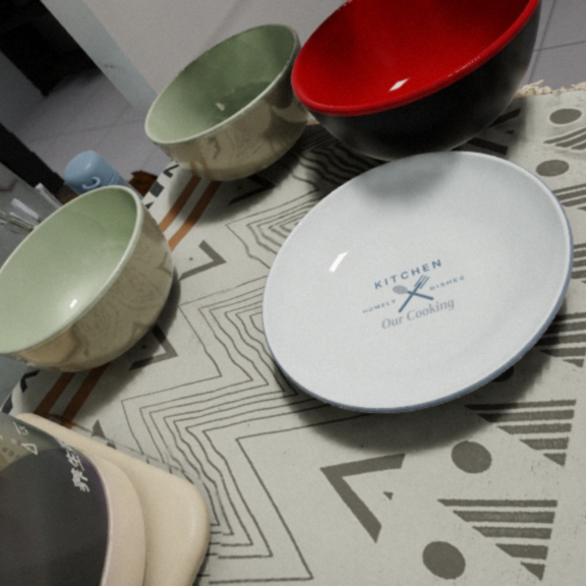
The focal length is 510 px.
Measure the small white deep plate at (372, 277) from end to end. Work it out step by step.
Actual size: about 16.5 cm
Edges: (271, 354), (563, 209)
Size in the image = sqrt((563 - 271)^2 + (354 - 209)^2) = 326 px
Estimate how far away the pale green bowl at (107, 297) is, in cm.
32.8
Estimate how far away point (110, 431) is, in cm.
34.4
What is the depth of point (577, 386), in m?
0.224
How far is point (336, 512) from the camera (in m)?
0.243
